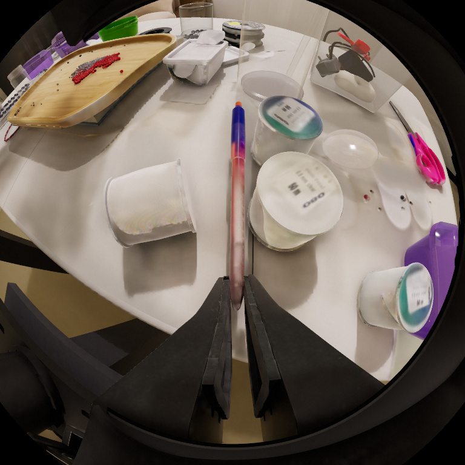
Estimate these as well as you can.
Operator: Break down the path from the hand to the white plastic case located at column 208, row 59 into its three gripper-frame parts.
Robot: Left: 1.0 inches, up: 6.0 inches, forward: 5.8 inches.
Operator: how much further does the gripper need to advance to be level with the wooden tray located at column 100, row 89
Robot: 5.5 inches.
Operator: What distance along the pointing axis separates the jaws from the pink scissors located at column 433, row 163?
Robot: 4.9 inches.
Operator: Where do I need to move, side to side and up and down, to be pointing at the wooden tray located at column 100, row 89?
Robot: Left: 5.9 inches, up: 5.5 inches.
Operator: how much to nudge the hand left or right for the pink scissors located at column 433, row 163
Robot: Right: 11.8 inches.
Operator: What's the end-effector-frame vertical offset between the gripper's line and the pink scissors located at column 433, row 163?
Robot: Up: 3.0 inches.
